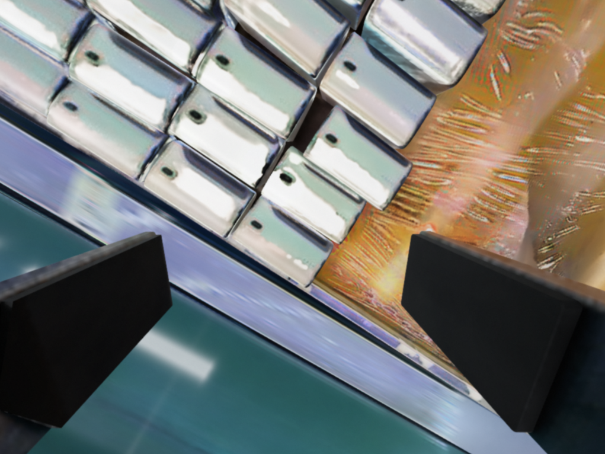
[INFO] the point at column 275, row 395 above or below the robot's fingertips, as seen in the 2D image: below
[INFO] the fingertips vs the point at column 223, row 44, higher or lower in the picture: lower
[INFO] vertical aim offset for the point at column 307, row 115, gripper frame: 8 centimetres up
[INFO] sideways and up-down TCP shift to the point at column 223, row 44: 4 centimetres left, 11 centimetres up
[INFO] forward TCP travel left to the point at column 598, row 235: 11 centimetres
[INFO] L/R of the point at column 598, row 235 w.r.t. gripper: right
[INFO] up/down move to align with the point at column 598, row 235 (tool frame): 1 centimetre down
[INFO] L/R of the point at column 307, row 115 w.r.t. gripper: right
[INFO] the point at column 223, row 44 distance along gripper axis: 9 centimetres
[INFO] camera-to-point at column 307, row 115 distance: 18 centimetres
